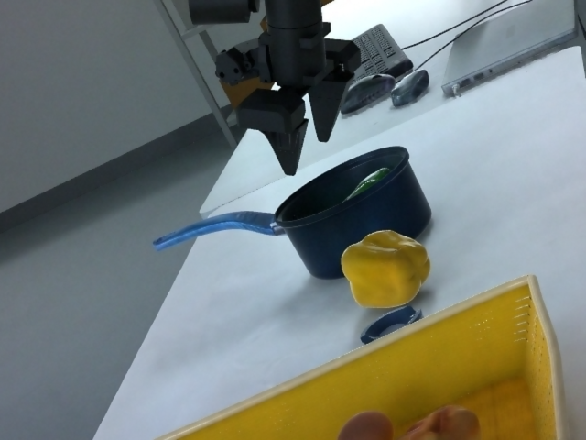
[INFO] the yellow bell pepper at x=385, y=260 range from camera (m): 1.7
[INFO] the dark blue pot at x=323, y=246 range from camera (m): 1.9
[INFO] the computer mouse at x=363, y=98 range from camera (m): 2.6
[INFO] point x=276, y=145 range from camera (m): 1.7
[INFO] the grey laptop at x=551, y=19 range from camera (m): 2.5
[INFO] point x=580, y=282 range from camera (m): 1.5
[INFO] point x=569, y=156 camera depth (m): 1.9
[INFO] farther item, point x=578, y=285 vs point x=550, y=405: point x=578, y=285
